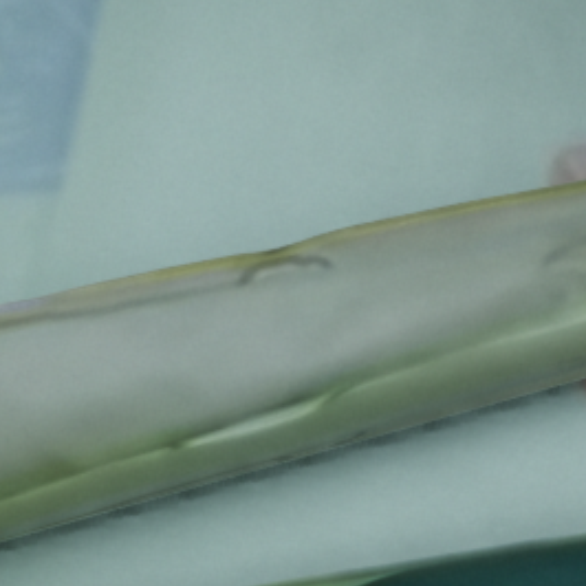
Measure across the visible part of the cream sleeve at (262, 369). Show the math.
Real size ≈ 5.2 cm
Edge pixels: (240, 253), (280, 462)
Size in pixels = sqrt((280 - 240)^2 + (462 - 253)^2) = 213 px
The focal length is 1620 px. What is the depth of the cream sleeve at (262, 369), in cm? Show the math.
Depth = focal length * real size / size in pixels = 1620 * 5.2 / 213 = 39.5 cm
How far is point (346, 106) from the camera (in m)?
0.453
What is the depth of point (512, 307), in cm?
37.8
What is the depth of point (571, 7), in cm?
46.9
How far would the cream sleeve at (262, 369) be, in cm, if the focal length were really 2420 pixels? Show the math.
Depth = focal length * real size / size in pixels = 2420 * 5.2 / 213 = 59.1 cm
